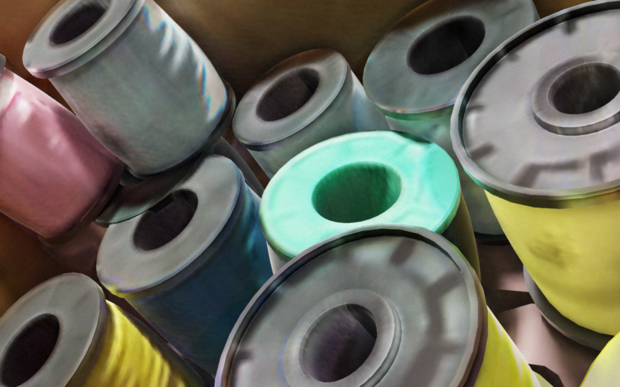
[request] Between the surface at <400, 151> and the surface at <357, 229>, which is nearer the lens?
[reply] surface at <357, 229>
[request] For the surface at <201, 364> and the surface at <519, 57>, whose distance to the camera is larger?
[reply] surface at <201, 364>
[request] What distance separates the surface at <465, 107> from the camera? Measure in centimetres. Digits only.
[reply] 20.2
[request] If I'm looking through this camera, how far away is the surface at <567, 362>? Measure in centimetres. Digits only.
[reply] 22.1
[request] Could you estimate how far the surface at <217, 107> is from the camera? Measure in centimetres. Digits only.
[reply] 27.3
